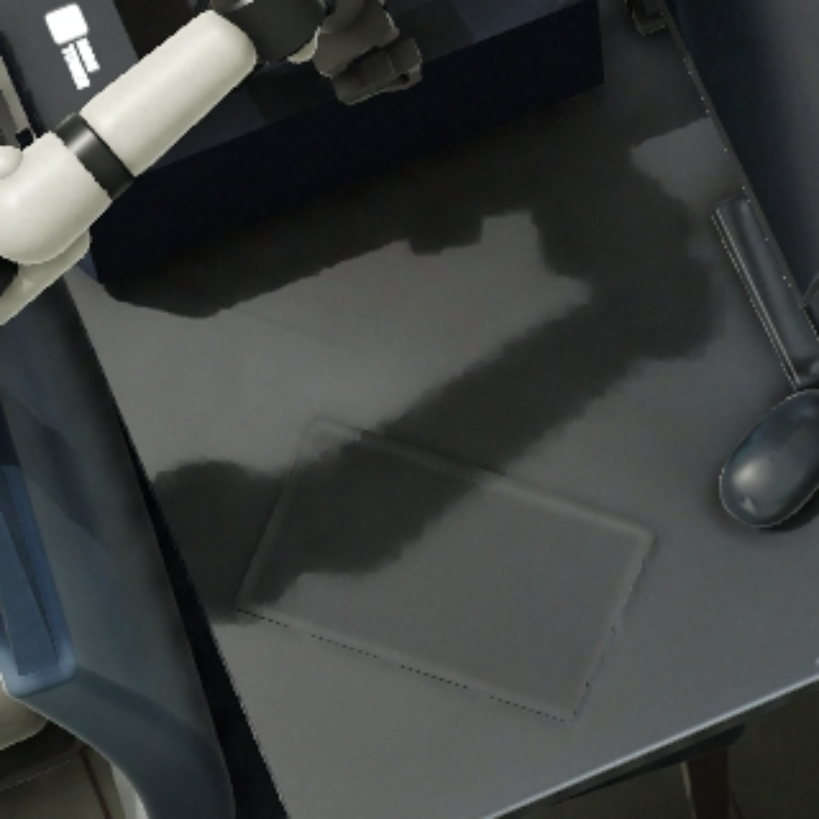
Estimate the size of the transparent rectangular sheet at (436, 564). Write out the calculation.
Actual size ≈ 27.3 cm
Opposite edges: (274, 509), (613, 626)
Size in pixels = √((613 − 274)² + (626 − 509)²) = 359 px
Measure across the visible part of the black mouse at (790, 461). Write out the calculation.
Actual size ≈ 6.8 cm
Opposite edges: (750, 428), (818, 485)
Size in pixels = √((818 − 750)² + (485 − 428)²) = 89 px
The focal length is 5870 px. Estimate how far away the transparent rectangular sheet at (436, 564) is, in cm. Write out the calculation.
Depth = focal length × actual size / size in pixels = 5870 × 27.3 / 359 = 446.4 cm
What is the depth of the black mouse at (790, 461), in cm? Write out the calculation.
Depth = focal length × actual size / size in pixels = 5870 × 6.8 / 89 = 448.5 cm
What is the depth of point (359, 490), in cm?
443.0
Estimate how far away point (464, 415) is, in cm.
445.7
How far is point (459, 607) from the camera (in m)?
4.392
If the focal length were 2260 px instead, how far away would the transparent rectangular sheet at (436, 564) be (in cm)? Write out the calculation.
Depth = focal length × actual size / size in pixels = 2260 × 27.3 / 359 = 171.9 cm
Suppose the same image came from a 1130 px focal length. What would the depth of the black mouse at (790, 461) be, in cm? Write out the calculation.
Depth = focal length × actual size / size in pixels = 1130 × 6.8 / 89 = 86.3 cm
